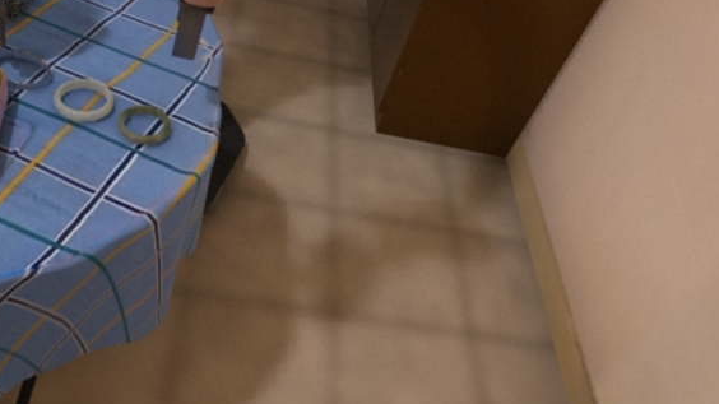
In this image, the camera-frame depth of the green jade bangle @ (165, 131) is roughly 0.855m.
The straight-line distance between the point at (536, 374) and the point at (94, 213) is 1.099m.
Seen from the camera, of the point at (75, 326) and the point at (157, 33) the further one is the point at (157, 33).
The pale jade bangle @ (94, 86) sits 0.876m from the camera.
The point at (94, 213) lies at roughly 0.762m from the camera.
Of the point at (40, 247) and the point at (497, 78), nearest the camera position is the point at (40, 247).
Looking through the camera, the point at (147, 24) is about 1.000m away.
